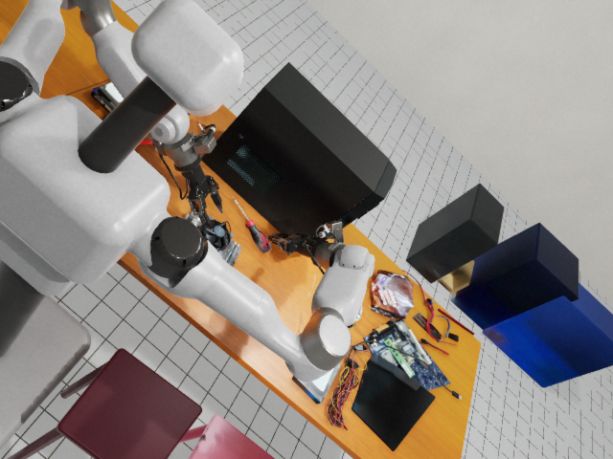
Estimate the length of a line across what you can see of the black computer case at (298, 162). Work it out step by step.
Actual size: about 44.0 cm
Edge pixels: (244, 110), (356, 218)
Size in pixels = sqrt((356 - 244)^2 + (218 - 110)^2) = 156 px
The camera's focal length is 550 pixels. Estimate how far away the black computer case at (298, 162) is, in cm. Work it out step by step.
Depth = focal length * actual size / size in pixels = 550 * 44.0 / 156 = 155.1 cm
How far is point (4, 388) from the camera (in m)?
1.550
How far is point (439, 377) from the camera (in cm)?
177.9
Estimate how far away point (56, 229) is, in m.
0.953
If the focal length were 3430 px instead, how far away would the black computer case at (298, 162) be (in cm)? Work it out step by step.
Depth = focal length * actual size / size in pixels = 3430 * 44.0 / 156 = 967.4 cm
